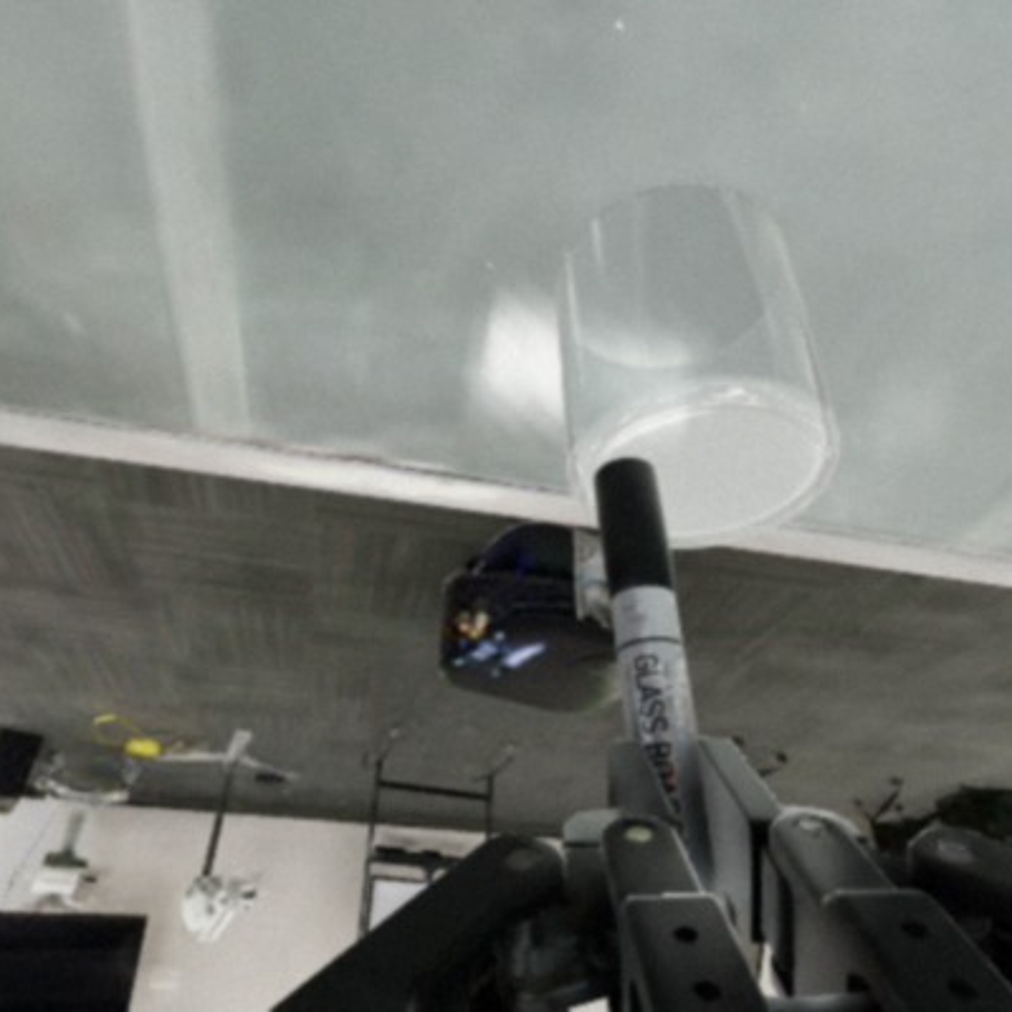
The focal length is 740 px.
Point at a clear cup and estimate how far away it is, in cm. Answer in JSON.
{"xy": [717, 368], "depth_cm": 18.8}
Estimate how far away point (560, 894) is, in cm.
10.7
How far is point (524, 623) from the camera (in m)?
2.073
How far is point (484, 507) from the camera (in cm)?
38.2
